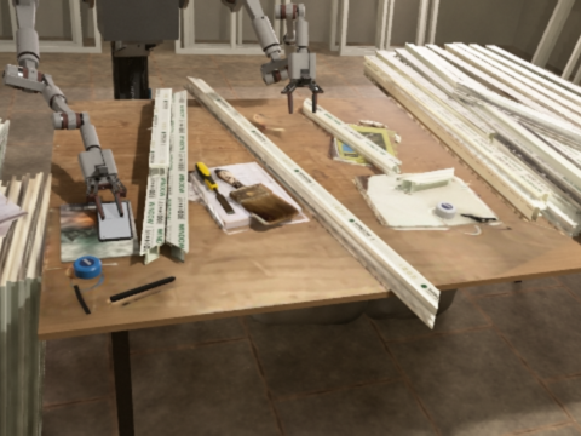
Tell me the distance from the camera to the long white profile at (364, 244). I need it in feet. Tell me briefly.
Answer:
5.0 feet.
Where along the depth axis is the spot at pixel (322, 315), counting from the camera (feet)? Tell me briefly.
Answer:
8.7 feet.
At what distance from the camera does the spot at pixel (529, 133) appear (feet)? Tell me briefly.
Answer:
Close to 6.6 feet.
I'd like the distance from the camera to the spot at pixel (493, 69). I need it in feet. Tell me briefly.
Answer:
That's 8.7 feet.
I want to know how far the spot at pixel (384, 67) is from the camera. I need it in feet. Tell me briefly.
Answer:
About 8.9 feet from the camera.
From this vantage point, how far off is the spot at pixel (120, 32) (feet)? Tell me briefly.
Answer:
About 7.2 feet from the camera.
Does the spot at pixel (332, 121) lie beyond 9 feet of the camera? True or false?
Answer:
false
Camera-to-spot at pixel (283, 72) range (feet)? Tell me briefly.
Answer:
The camera is 7.3 feet from the spot at pixel (283, 72).
